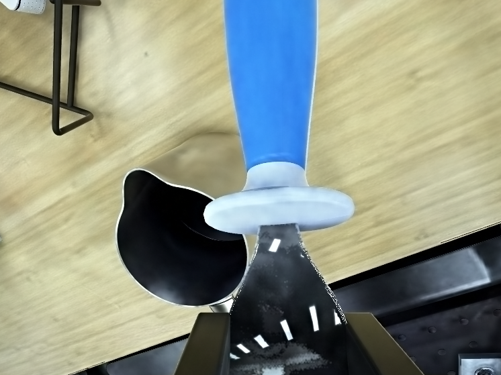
> Does the TCP fall short of the black wire rack at (76, 1) after 9cm along its heading? (Y/N)
Y
> Would the gripper have to move left or right to meet the black wire rack at (76, 1)? Tell me briefly.
Relative to my fingers, the black wire rack at (76, 1) is on my left.
